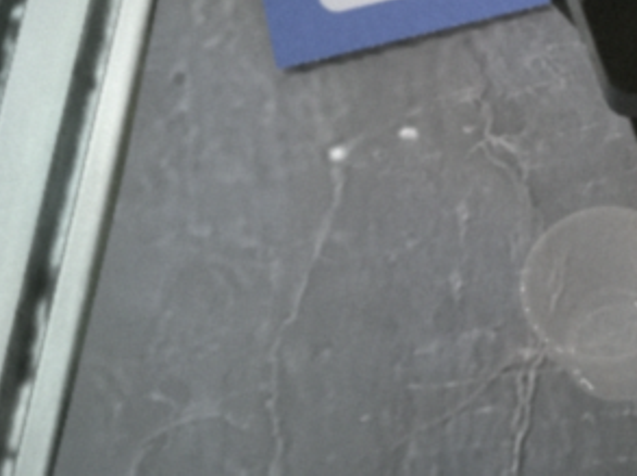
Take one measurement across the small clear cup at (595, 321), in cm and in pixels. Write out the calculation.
True size ≈ 4.9 cm
Edges: (575, 382), (632, 209)
Size in the image = √((632 - 575)² + (382 - 209)²) = 182 px
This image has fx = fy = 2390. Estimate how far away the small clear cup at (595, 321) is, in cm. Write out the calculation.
Distance from the camera = focal length × true size / size in the image = 2390 × 4.9 / 182 = 64.3 cm
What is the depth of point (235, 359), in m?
0.676
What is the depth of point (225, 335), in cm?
68.0
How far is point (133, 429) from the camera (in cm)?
66.8
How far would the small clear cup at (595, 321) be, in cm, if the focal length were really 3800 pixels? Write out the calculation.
Distance from the camera = focal length × true size / size in the image = 3800 × 4.9 / 182 = 102.3 cm
